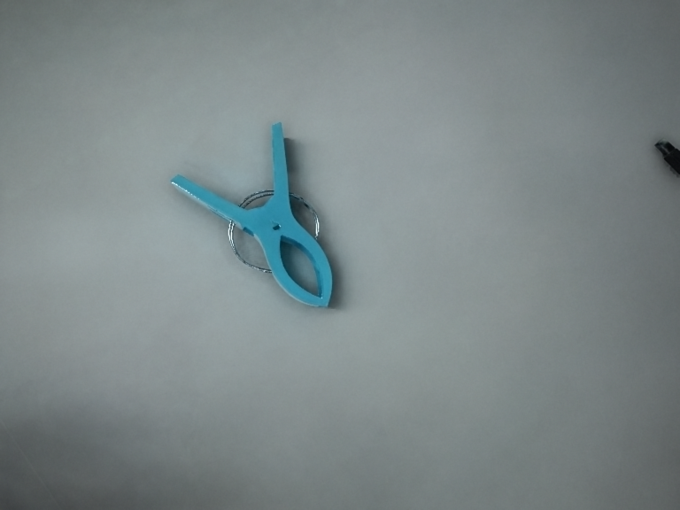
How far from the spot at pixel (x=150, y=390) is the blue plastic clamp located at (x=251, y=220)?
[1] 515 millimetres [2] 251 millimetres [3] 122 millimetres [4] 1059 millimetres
3
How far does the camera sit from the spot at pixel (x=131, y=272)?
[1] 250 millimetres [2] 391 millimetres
1
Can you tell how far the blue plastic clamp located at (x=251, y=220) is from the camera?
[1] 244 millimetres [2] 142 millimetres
1
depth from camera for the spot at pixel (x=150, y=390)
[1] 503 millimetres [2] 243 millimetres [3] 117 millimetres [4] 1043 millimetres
2
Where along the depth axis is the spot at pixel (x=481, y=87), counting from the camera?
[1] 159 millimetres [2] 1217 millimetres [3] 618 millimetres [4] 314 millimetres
4
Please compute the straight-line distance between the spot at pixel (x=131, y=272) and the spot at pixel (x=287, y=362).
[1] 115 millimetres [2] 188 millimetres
1
